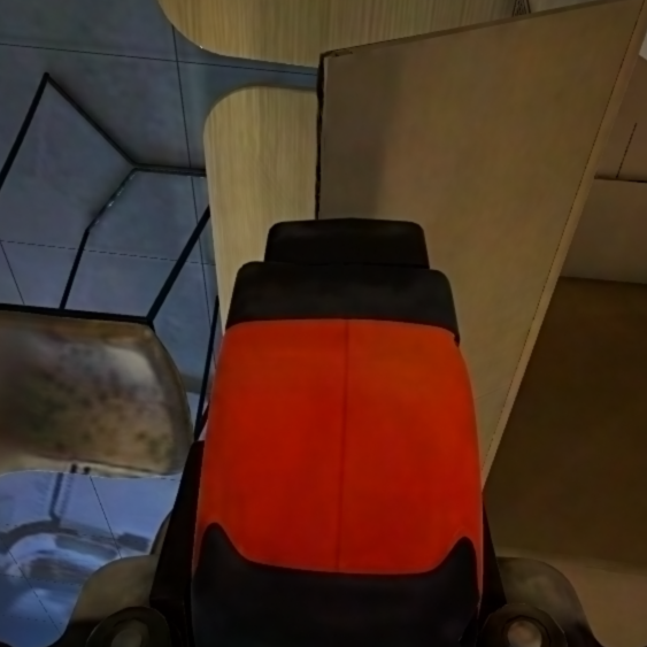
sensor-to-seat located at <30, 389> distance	50.4 inches
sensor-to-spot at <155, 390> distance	48.1 inches
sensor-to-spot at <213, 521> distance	3.9 inches
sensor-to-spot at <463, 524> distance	3.7 inches
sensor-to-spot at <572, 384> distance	20.0 inches
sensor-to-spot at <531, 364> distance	20.5 inches
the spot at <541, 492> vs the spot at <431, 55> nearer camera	the spot at <431, 55>
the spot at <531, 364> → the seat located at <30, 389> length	40.3 inches
